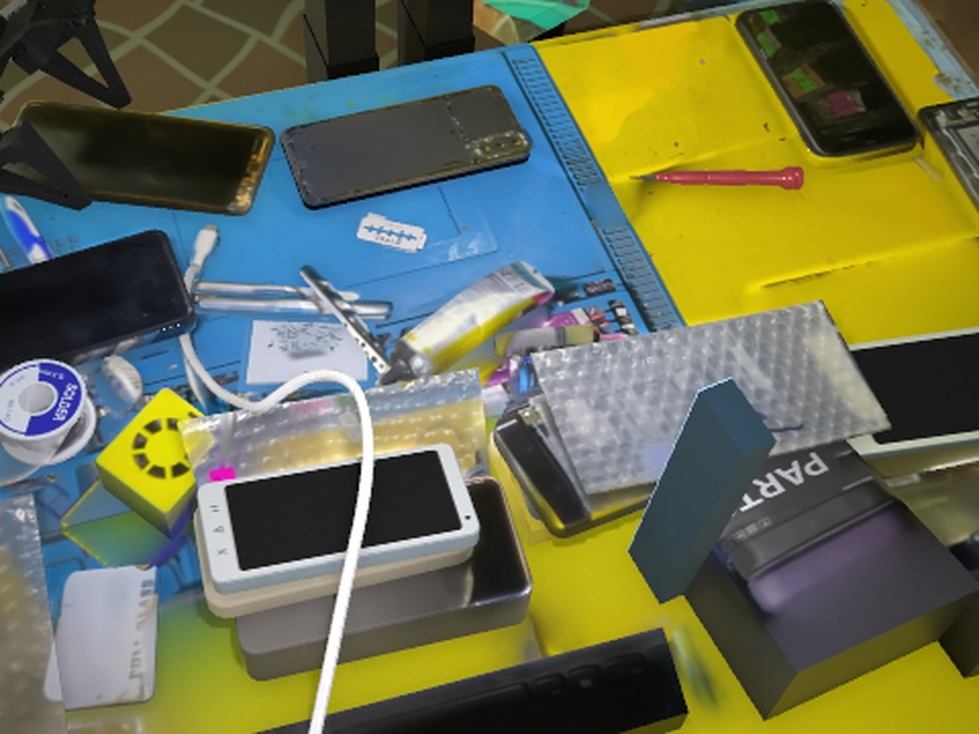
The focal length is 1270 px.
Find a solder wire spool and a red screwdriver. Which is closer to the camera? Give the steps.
Solder wire spool: at (56, 423), depth ≈ 71.0 cm
Red screwdriver: at (788, 174), depth ≈ 86.5 cm
Comparison: 71.0 < 86.5
Closer to the camera: solder wire spool
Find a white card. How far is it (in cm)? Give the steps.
Pixel: (109, 669)
Edge pixels: (108, 569), (108, 707)
Size in the image = 707 - 569 = 138 px
Actual size ≈ 7.7 cm
Distance = focal length × actual size / size in the image = 1270 × 7.7 / 138 = 70.9 cm
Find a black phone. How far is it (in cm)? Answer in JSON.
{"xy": [80, 315], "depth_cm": 76.5}
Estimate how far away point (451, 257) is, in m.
0.828
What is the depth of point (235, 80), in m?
1.996
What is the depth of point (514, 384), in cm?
76.8
